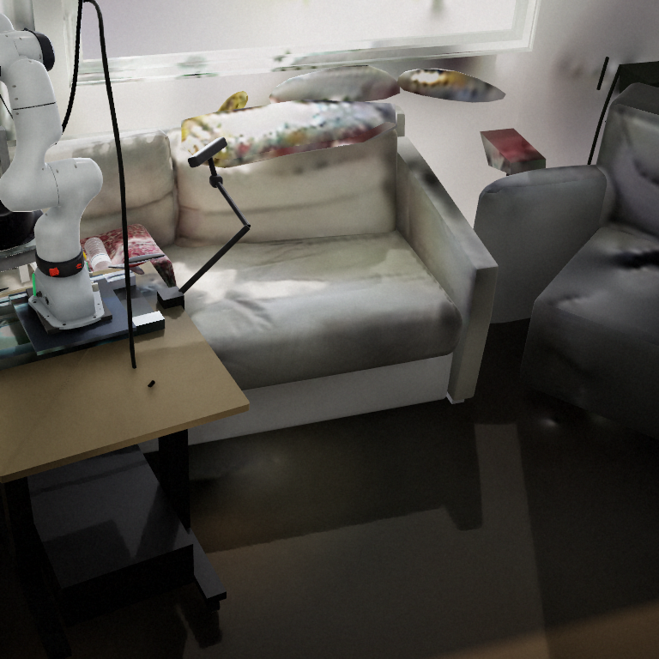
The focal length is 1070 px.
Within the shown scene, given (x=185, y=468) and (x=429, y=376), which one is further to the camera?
(x=429, y=376)

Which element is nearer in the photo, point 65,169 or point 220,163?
point 65,169

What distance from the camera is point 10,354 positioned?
2.668 meters

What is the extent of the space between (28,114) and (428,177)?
1.726 m

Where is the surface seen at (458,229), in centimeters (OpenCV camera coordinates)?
(44.3, -34.3, 367.4)

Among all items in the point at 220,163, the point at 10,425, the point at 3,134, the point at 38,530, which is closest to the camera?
the point at 10,425

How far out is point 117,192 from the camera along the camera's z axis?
144.59 inches

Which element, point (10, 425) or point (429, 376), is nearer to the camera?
point (10, 425)

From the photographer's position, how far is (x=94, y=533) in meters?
2.974

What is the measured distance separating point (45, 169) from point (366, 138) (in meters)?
1.388

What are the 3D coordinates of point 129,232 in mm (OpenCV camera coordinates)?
(-682, -331, 3642)

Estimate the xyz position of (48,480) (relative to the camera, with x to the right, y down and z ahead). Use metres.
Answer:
(-0.822, 0.440, 3.129)

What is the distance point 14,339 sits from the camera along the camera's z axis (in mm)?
2767

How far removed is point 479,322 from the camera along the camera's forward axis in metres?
3.647

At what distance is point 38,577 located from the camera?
3.033 meters

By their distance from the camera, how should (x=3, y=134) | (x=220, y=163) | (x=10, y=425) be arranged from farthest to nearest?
(x=220, y=163) → (x=3, y=134) → (x=10, y=425)

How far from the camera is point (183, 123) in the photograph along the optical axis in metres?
3.628

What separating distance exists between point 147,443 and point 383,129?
4.399 ft

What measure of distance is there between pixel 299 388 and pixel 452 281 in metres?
0.651

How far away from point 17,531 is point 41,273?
71.4cm

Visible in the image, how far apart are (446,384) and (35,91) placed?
1861 mm

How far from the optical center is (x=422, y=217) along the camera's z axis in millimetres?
3881

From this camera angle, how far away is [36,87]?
254.5 cm
